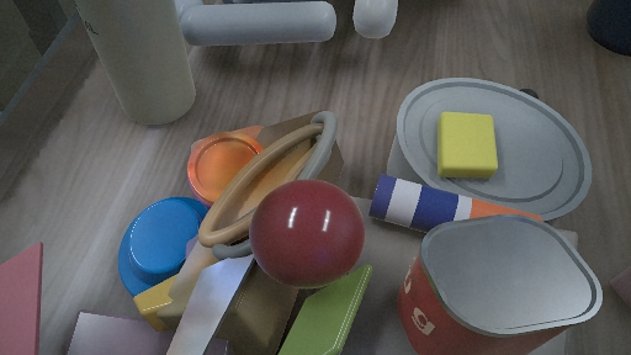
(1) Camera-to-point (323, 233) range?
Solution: 8.2 in
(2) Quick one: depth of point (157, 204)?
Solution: 11.6 in
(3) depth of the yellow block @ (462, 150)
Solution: 11.6 in
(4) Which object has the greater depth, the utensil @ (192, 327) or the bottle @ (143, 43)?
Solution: The bottle
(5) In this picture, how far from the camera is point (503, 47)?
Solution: 17.3 in
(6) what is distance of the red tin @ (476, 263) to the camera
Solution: 7.9 in
